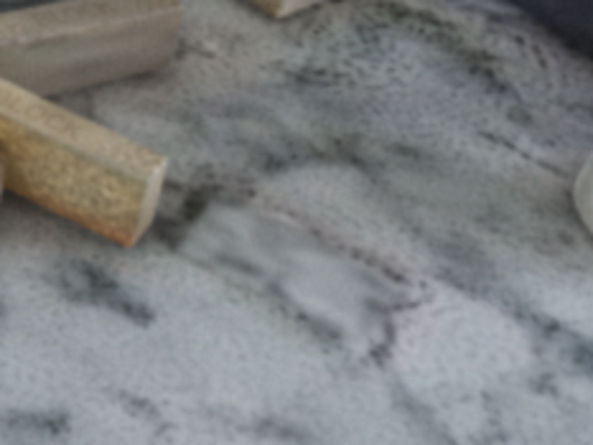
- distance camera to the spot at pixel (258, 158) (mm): 378
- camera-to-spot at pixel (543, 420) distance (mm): 327
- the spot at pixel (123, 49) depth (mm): 380
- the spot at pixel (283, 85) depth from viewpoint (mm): 412
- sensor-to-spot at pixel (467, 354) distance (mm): 338
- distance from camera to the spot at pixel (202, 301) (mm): 325
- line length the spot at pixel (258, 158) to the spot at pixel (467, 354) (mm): 92
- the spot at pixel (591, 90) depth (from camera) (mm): 465
